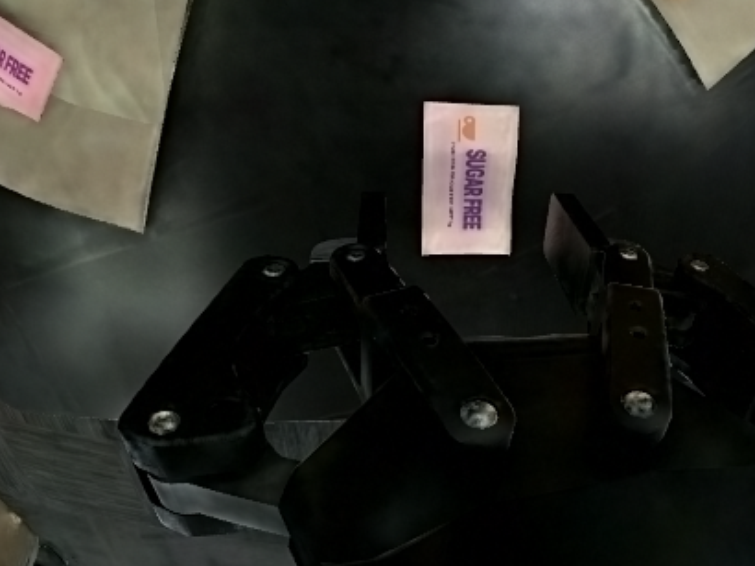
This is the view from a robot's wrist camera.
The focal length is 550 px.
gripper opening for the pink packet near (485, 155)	3 cm
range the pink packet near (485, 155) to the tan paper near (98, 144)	15 cm
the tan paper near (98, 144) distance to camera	19 cm
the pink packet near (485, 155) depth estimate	20 cm
